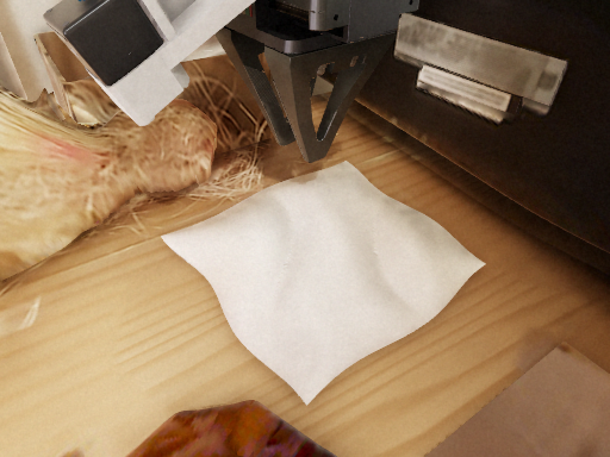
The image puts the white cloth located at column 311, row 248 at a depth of 9.4 inches.
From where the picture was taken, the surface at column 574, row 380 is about 7.5 inches away.
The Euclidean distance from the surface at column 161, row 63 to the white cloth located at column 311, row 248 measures 4.8 inches.
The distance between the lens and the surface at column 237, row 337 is 7.8 inches.
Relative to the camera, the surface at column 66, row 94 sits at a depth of 9.4 inches.
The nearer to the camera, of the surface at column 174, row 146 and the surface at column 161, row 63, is the surface at column 161, row 63.
